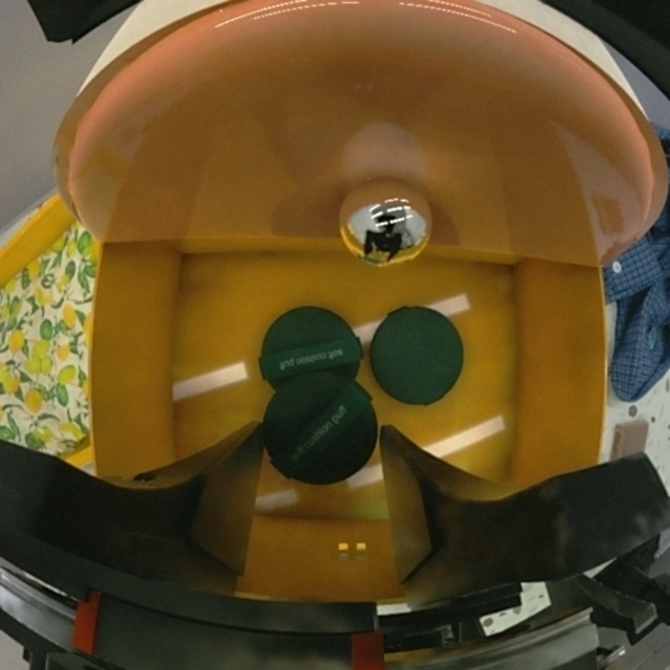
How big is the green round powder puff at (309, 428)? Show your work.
Actual size: about 5.1 cm
Edges: (263, 428), (377, 428)
Apparent size = 377 - 263 = 114 px
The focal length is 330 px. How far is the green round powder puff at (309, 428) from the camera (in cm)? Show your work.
Depth = focal length * actual size / apparent size = 330 * 5.1 / 114 = 14.8 cm
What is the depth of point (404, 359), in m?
0.171
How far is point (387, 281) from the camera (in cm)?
18.2
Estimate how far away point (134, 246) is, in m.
0.130
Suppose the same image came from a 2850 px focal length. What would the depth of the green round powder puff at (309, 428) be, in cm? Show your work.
Depth = focal length * actual size / apparent size = 2850 * 5.1 / 114 = 127.5 cm
